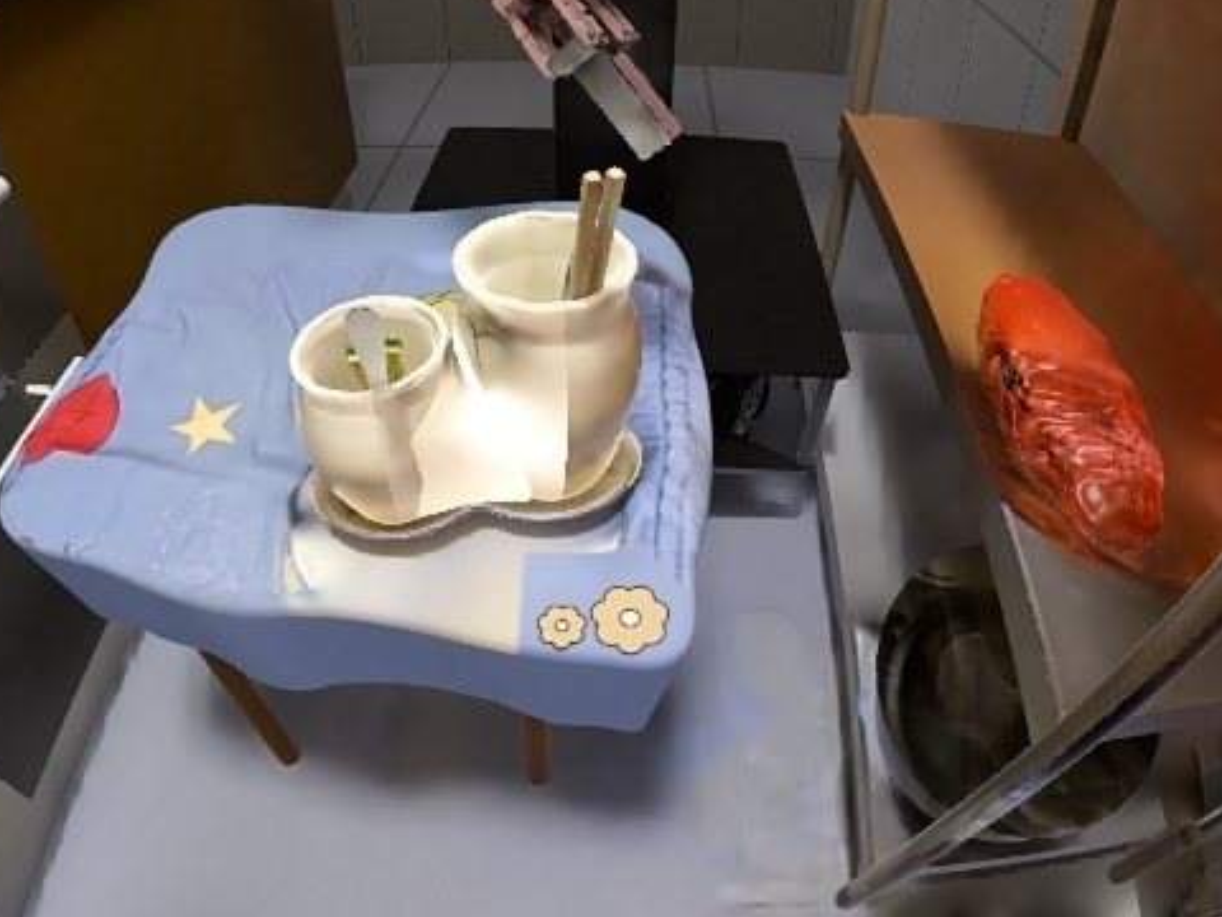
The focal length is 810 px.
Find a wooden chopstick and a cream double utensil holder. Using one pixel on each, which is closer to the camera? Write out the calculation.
Wooden chopstick: at (614, 194), depth ≈ 30.8 cm
Cream double utensil holder: at (543, 370), depth ≈ 37.0 cm
Compare the depths: 30.8 < 37.0
Closer: wooden chopstick
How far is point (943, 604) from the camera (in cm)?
69.6
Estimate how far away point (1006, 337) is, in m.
0.559
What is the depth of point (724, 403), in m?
1.061
